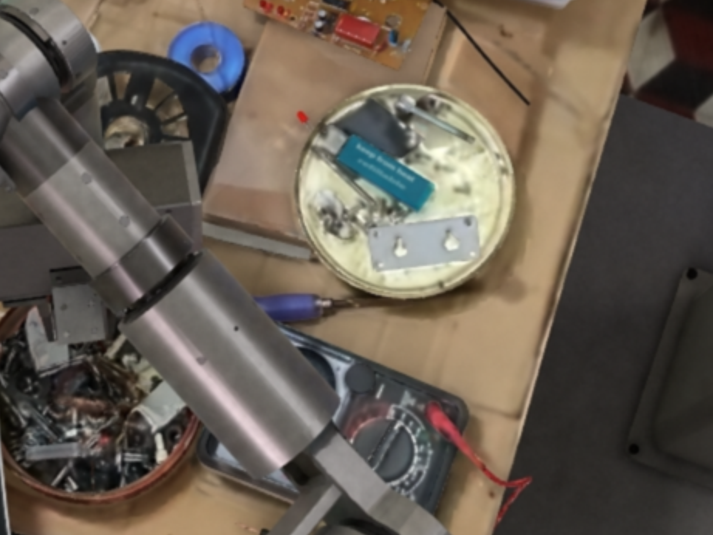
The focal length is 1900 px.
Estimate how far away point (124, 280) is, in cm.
92.2
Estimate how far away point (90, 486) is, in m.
1.222
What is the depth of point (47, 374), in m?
1.248
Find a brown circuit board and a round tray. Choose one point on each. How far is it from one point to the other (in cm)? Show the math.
Brown circuit board: pixel (325, 0), depth ≈ 131.2 cm
Round tray: pixel (483, 187), depth ≈ 128.4 cm
Difference across the image ≈ 16.6 cm
Depth difference = 131.2 - 128.4 = 2.8 cm
Distance = √(difference across the image² + depth difference²) = √(16.6² + 2.8²) = 16.8 cm
